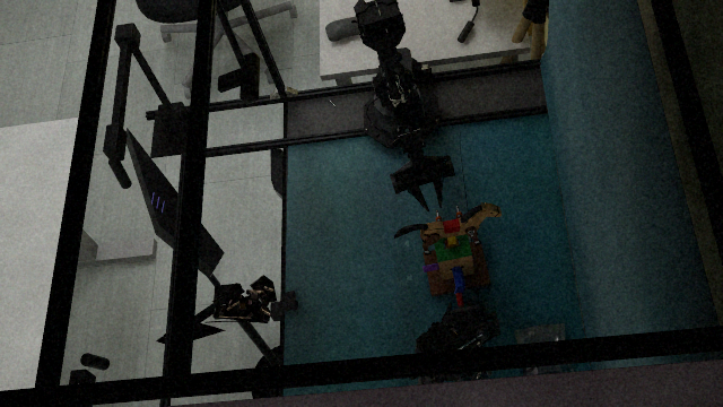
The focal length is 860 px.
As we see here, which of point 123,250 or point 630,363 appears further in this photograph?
point 123,250

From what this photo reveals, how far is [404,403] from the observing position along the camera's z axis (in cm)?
92.6

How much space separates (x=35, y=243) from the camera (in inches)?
93.95

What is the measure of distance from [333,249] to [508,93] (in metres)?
0.644

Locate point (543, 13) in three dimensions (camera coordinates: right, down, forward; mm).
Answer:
(485, -506, 2283)

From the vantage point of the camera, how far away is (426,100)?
91.08 inches

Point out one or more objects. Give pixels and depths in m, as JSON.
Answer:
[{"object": "horse", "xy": [476, 218], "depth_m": 1.880}]

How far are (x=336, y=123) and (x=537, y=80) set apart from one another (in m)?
0.560

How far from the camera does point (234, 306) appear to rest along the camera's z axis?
2.175m

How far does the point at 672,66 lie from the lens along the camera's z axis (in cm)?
102.8

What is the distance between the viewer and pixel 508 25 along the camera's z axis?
243.5 centimetres

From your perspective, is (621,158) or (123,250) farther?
(123,250)

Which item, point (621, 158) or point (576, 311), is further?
point (576, 311)

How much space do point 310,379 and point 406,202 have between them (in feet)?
4.319

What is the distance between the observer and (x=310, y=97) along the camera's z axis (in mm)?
2427

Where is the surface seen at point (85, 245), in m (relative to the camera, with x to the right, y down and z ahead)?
(-0.982, 0.151, 3.051)

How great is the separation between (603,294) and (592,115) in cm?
37.5

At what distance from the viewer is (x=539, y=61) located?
2.340 meters
